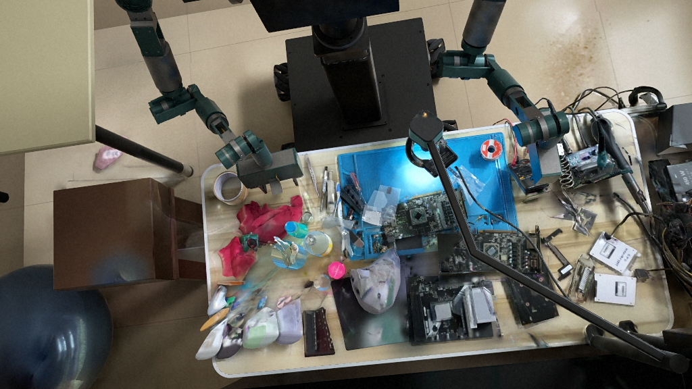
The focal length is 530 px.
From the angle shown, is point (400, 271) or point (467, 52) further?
point (400, 271)

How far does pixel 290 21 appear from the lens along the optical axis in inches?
47.79

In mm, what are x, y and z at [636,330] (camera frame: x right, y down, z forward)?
(719, 338, 1315)

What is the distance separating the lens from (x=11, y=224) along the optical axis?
7.882 ft

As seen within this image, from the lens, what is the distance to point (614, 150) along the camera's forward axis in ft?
4.45

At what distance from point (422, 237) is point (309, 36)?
3.497 feet

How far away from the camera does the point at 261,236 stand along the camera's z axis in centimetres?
147.0

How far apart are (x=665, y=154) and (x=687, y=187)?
0.13 meters

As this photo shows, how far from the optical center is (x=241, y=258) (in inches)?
57.32

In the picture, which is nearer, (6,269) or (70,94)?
(70,94)

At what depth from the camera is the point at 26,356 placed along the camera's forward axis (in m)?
1.91

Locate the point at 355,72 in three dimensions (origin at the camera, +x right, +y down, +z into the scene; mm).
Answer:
(27, -355, 1546)

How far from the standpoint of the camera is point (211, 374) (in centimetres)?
216.8

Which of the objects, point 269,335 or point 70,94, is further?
point 70,94

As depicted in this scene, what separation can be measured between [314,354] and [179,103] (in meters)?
0.75

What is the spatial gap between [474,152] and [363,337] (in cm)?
57.9

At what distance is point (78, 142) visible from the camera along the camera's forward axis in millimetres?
1616
